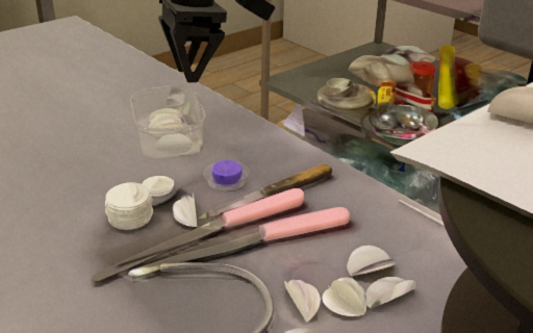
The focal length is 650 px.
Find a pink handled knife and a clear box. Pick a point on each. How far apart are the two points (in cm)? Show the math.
Pink handled knife: pixel (298, 198), depth: about 79.0 cm
Clear box: pixel (171, 143), depth: about 88.7 cm
Offset in the image plane: about 18.2 cm
Depth offset = 88.7 - 79.0 = 9.7 cm
Distance = sqrt(offset in the image plane^2 + depth offset^2) = sqrt(18.2^2 + 9.7^2) = 20.6 cm
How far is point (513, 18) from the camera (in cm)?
87.6
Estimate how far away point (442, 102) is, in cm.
181.2
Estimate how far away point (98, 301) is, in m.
0.66
